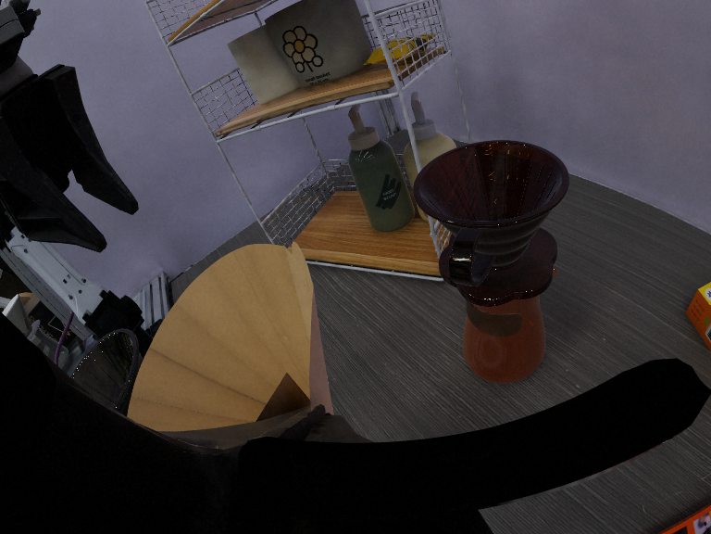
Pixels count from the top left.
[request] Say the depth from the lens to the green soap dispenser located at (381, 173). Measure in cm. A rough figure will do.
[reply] 45 cm
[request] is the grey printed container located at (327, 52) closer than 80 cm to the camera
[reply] yes
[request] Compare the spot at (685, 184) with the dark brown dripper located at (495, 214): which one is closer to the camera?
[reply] the dark brown dripper located at (495, 214)
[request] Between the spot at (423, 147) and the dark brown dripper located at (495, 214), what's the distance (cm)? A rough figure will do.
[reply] 20 cm
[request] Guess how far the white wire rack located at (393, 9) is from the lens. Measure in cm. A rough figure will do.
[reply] 25 cm
